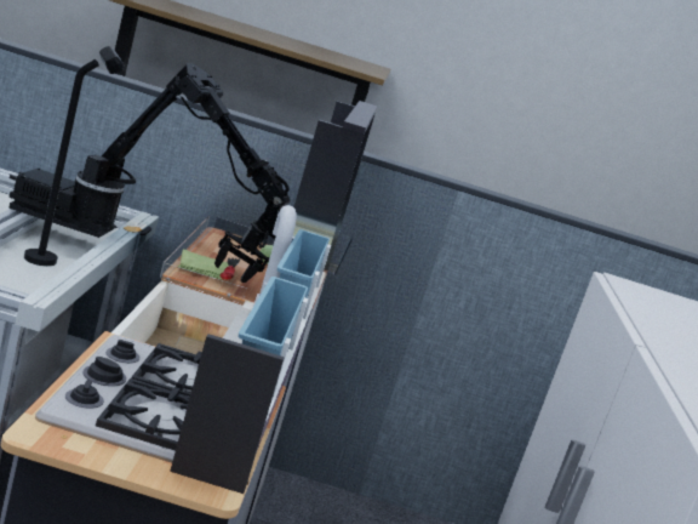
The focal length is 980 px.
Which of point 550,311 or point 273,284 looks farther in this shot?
point 550,311

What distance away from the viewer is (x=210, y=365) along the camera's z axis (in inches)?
45.02

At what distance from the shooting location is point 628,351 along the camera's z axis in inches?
64.39

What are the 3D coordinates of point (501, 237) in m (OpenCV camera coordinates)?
(0.342, -0.056, 2.195)

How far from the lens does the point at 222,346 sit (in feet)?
3.726

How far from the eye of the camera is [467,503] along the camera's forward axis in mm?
2331

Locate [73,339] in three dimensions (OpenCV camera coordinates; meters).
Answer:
(-0.631, 0.176, 2.245)

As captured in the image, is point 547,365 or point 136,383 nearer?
point 136,383

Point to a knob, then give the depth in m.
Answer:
(103,371), 1.328 m

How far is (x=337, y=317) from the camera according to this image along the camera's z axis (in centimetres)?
225.9

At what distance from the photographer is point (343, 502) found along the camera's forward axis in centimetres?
228.6

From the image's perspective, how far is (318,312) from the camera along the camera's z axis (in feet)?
7.414

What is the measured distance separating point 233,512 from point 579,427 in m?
0.847

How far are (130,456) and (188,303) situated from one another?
0.661 m

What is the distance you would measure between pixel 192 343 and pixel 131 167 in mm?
576

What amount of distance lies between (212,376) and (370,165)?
1112 millimetres

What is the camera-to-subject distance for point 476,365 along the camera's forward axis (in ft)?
7.413

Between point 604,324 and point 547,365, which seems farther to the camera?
point 547,365
